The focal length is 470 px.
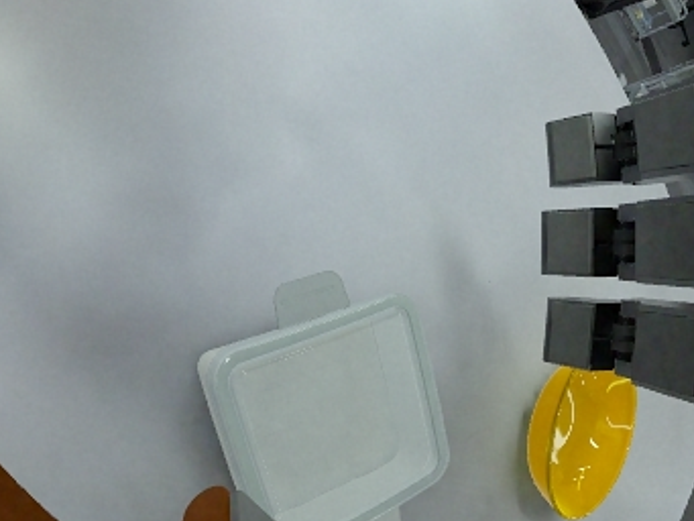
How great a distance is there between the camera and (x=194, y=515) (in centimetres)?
10.9

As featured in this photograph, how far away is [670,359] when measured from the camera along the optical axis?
135 millimetres

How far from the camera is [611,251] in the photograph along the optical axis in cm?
17.6

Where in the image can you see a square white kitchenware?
[353,373]

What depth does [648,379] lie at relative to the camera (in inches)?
5.68

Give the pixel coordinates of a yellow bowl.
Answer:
(568,424)

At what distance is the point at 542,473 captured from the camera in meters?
0.299

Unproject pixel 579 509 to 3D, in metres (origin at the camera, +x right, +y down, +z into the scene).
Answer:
(0.197, 0.211, 0.324)

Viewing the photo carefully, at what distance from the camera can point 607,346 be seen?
0.174m

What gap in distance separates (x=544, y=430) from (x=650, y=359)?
0.185m

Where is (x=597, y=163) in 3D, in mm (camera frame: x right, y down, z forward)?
(103, -37, 170)

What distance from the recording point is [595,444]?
1.236 ft

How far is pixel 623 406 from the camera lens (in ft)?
1.226
